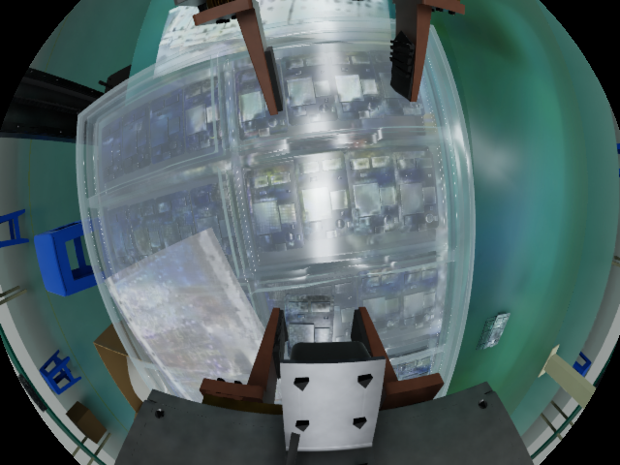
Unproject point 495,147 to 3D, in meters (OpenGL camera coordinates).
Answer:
(0.228, 0.104, -0.196)

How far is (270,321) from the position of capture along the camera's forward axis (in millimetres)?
121

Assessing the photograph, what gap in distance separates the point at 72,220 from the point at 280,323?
1.782 m

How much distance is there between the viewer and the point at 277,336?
0.365ft

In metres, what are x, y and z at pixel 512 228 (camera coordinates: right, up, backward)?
(0.271, 0.006, -0.214)

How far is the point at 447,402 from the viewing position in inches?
2.25

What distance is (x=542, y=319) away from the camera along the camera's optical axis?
0.245 metres

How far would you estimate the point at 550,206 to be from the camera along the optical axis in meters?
0.207

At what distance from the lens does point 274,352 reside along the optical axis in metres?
0.101

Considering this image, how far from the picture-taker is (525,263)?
0.223 m

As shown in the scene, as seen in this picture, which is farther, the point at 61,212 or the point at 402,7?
the point at 61,212

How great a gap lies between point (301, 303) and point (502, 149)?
0.295m

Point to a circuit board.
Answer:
(492, 335)

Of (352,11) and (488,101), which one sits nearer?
(352,11)

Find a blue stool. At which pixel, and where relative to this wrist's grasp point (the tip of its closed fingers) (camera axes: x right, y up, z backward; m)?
(64, 279), offset (-1.039, -0.138, -0.383)

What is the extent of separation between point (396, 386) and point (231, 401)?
0.067 metres

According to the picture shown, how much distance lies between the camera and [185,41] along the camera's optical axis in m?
0.169

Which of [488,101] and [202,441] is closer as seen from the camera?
[202,441]

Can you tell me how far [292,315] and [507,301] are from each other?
1.055 ft
